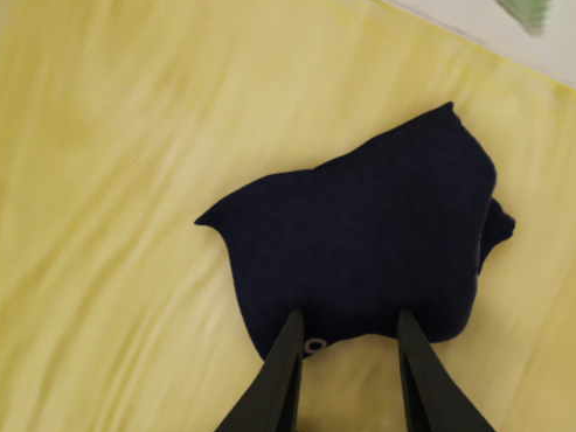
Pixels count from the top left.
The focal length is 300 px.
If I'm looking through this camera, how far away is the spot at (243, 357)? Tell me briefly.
Roughly 14.6cm from the viewpoint.

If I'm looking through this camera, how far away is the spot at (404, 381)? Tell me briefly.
Roughly 9.8cm from the viewpoint.

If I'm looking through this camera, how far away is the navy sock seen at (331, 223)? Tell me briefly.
Roughly 12.1cm from the viewpoint.

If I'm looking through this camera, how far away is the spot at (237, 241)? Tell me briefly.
Roughly 13.2cm from the viewpoint.

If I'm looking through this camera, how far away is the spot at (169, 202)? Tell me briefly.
Roughly 15.7cm from the viewpoint.

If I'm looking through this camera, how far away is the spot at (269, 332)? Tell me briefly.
Roughly 12.5cm from the viewpoint.

